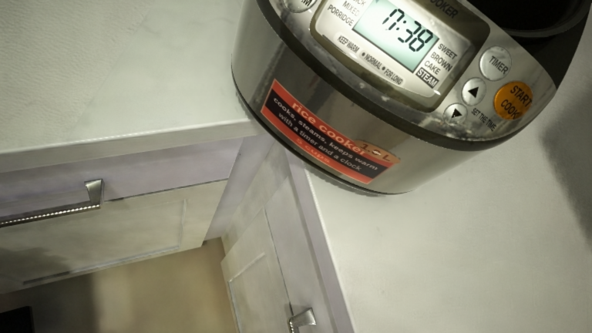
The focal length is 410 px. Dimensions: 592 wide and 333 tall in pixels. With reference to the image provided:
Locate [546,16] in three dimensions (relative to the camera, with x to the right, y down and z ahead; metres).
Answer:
(0.200, -0.120, 0.326)

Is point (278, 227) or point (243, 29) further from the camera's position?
point (278, 227)

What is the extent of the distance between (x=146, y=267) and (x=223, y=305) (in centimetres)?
25.0

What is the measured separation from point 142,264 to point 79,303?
0.593 feet

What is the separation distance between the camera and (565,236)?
1.388 feet

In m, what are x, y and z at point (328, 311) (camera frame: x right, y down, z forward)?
(0.034, 0.152, 0.426)

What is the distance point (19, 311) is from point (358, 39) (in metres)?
1.100

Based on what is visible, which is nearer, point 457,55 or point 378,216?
point 457,55

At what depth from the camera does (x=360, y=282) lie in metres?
0.343

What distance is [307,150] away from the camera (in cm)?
30.8

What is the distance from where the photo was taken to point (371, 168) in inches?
11.44

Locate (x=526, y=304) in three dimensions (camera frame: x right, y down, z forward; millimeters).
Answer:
(216, 130, 381)

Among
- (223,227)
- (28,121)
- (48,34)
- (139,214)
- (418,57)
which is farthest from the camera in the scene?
(223,227)

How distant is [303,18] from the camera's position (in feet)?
0.740

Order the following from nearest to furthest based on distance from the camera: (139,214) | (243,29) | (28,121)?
(243,29)
(28,121)
(139,214)

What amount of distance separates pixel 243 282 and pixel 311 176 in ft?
1.919

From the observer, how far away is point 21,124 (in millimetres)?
313

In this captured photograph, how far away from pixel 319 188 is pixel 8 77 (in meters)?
0.268

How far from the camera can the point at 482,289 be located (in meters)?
0.373

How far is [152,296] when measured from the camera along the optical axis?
3.762 feet

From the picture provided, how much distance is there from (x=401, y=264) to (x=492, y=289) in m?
0.094

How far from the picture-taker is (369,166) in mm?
290
